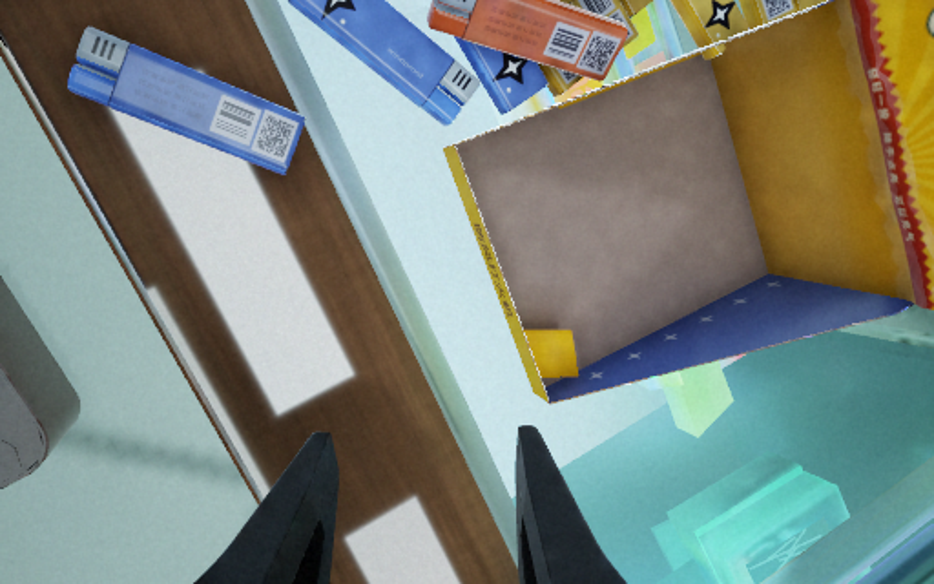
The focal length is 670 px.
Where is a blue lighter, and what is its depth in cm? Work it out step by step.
Location: (176, 106)
Endpoints: (172, 133), (197, 71)
Span in pixels = √((197 - 172)² + (133 - 71)²) = 67 px
True span ≈ 2.5 cm
Distance from the camera = focal length × true span / span in pixels = 670 × 2.5 / 67 = 25.0 cm
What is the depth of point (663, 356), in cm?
31.3
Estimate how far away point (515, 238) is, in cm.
31.1
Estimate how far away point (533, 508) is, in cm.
9.5
